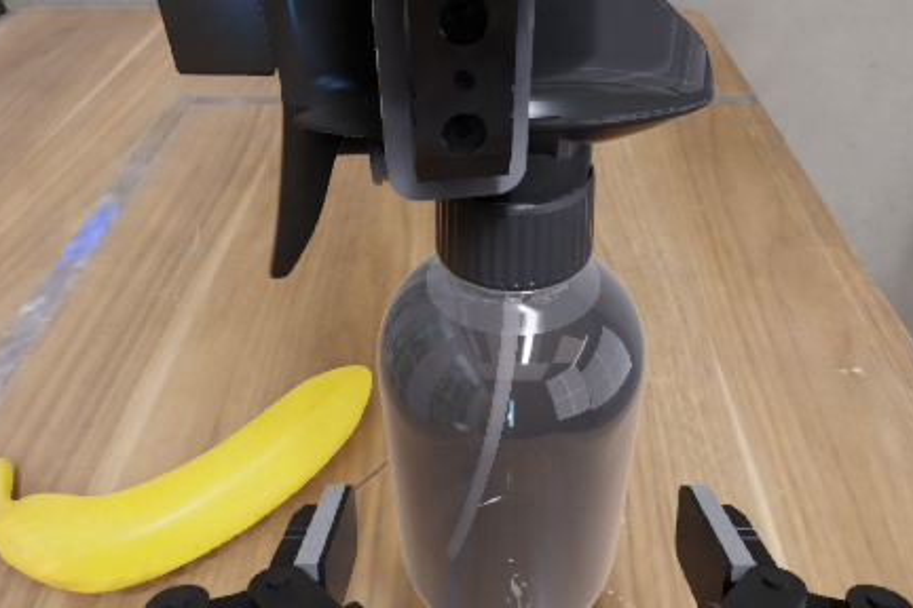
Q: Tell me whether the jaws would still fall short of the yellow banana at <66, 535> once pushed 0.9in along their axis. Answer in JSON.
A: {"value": true}
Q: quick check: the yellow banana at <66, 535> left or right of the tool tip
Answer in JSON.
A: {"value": "left"}
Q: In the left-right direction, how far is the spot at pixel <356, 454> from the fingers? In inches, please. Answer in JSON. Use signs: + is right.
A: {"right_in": -2.6}
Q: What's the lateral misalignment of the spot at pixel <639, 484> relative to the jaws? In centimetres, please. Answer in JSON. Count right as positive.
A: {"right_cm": 5.9}
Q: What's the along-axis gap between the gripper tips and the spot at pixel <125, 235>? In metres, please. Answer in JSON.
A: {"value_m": 0.279}
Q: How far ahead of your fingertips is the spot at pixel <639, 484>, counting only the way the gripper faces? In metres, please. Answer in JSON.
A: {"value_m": 0.109}
